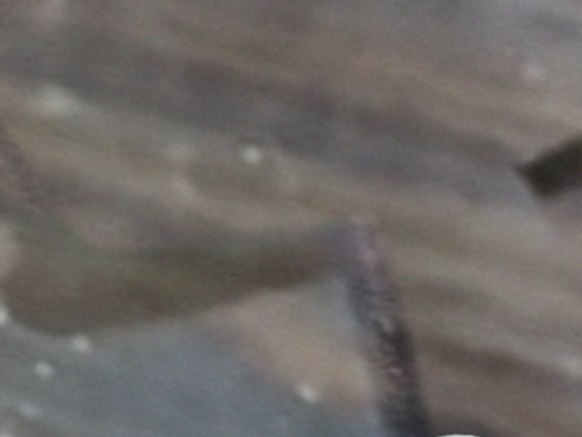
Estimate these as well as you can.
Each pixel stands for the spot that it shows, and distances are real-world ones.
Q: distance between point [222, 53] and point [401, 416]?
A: 5.6 centimetres
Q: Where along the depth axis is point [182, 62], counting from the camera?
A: 16.6 centimetres
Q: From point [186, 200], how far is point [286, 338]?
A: 2.4 centimetres
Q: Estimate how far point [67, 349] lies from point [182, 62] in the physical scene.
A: 4.5 centimetres
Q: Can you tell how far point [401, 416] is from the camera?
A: 17.4 centimetres
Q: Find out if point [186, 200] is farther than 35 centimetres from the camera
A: no
